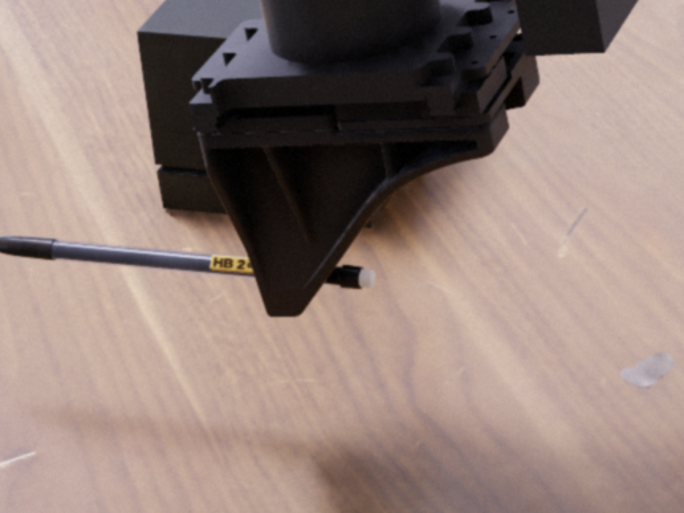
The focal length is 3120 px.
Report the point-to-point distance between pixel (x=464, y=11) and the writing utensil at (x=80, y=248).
6.8 in
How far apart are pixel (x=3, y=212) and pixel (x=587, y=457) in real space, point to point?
11.9 in
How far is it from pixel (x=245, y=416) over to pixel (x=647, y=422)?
5.6 in
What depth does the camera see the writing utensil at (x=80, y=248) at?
42.7 in
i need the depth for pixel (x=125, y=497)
41.9 in
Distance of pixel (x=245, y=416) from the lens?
43.3 in
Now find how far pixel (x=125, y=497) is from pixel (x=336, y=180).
5.3 in
